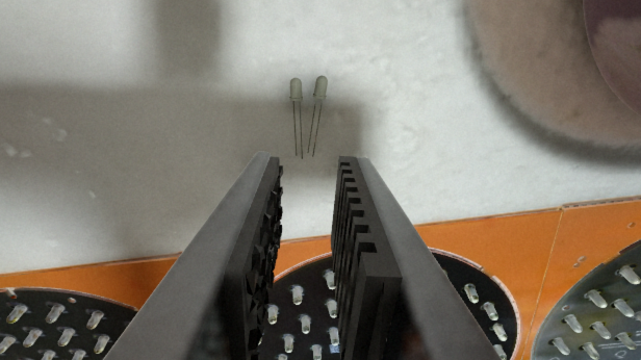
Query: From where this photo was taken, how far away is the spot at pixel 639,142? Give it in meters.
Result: 0.132 m
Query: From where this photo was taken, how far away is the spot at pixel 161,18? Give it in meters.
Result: 0.106 m
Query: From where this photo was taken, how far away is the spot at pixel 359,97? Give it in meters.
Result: 0.120 m
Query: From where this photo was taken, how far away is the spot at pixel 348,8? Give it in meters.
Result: 0.106 m
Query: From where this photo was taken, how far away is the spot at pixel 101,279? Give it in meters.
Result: 0.155 m
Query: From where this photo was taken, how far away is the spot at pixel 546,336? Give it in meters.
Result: 0.185 m
